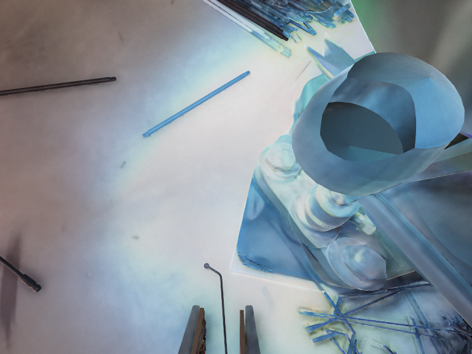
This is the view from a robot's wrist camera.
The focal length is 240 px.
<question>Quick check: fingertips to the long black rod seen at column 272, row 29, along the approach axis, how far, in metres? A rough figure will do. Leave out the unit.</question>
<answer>0.12</answer>
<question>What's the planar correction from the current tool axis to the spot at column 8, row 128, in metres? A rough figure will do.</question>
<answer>left 0.16, then up 0.10</answer>
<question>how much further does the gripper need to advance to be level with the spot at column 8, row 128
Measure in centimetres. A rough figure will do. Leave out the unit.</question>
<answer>7</answer>
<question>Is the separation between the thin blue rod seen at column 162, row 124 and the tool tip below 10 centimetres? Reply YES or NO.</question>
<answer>NO</answer>
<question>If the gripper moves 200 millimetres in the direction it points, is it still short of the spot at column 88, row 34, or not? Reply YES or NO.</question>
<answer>NO</answer>
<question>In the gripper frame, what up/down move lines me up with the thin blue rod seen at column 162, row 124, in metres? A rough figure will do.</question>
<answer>up 0.10</answer>
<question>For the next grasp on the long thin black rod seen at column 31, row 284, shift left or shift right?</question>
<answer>left</answer>
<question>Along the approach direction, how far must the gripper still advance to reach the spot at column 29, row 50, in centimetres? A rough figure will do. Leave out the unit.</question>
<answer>12</answer>
